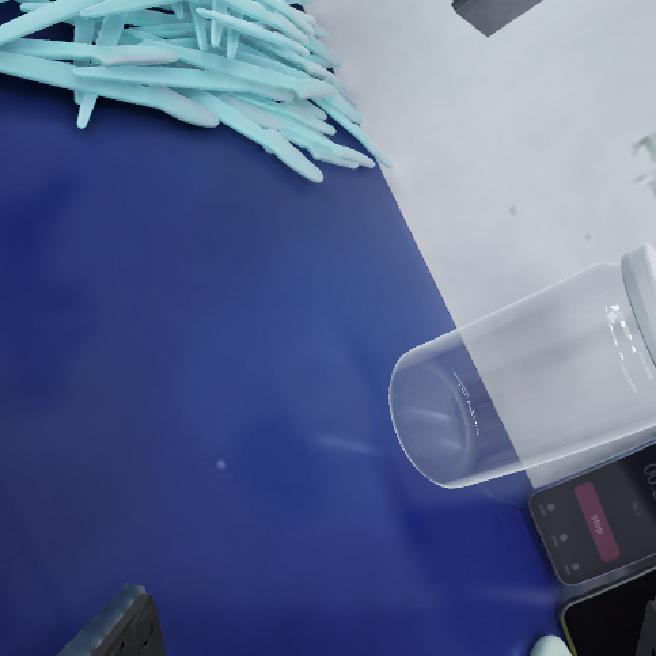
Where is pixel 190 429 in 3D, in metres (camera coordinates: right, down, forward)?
(-0.052, 0.039, 0.214)

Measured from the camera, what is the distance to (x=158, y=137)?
25.2 centimetres

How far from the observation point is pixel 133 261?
221mm

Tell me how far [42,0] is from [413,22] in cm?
27.2

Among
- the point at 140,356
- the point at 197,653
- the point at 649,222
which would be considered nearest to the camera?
the point at 197,653

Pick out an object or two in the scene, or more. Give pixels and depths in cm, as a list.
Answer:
- phone [645,508]: 32.9 cm
- teal stick [117,72]: 22.3 cm
- clear plastic jar [553,387]: 23.8 cm

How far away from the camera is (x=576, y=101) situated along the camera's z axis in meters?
0.332

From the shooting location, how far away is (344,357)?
0.292 meters

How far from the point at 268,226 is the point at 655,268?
7.29 inches

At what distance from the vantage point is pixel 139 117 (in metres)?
0.247

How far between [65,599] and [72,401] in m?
0.065

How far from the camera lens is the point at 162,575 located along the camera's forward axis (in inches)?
7.16

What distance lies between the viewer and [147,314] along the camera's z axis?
0.218 metres

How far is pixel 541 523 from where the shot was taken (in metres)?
0.355

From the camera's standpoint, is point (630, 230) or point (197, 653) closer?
point (197, 653)

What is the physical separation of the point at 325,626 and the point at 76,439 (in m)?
0.121

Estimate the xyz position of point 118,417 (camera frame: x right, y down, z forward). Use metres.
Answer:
(-0.073, 0.032, 0.194)

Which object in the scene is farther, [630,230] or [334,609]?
[630,230]
